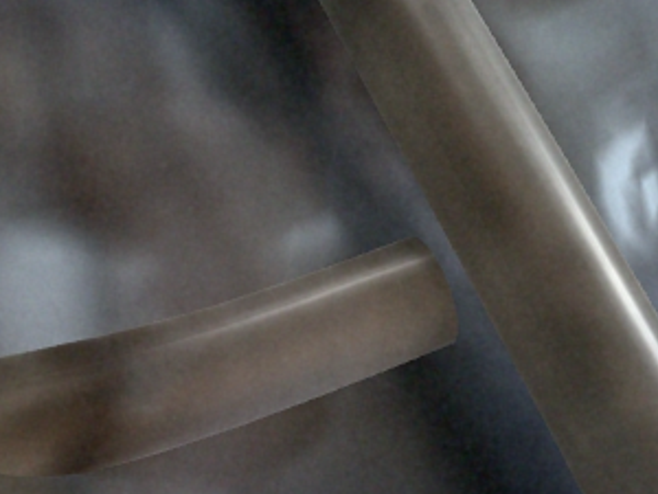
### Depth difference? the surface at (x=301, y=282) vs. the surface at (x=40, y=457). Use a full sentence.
The depth gap between the surface at (x=40, y=457) and the farther surface at (x=301, y=282) is 45 millimeters.

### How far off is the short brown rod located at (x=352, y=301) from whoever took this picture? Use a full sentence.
The depth of the short brown rod located at (x=352, y=301) is 333 millimeters.

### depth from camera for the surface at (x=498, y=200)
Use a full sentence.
The camera sees the surface at (x=498, y=200) at a depth of 312 millimeters.

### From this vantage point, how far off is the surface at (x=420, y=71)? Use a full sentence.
The camera sees the surface at (x=420, y=71) at a depth of 330 millimeters.

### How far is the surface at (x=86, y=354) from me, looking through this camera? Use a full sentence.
The surface at (x=86, y=354) appears at a camera distance of 308 millimeters.

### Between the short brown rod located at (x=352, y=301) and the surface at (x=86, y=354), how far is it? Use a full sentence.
From the surface at (x=86, y=354) to the short brown rod located at (x=352, y=301) it is 76 millimeters.

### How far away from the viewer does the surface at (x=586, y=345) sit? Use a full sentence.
In camera coordinates, the surface at (x=586, y=345) has a depth of 296 millimeters.

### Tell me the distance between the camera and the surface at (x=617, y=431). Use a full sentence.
The surface at (x=617, y=431) has a depth from the camera of 289 millimeters.

